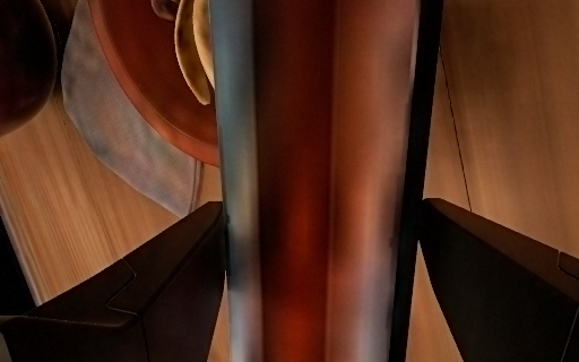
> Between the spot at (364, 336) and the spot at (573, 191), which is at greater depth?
the spot at (573, 191)
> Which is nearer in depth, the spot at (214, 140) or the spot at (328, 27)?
the spot at (328, 27)
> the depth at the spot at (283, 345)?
10.1 cm
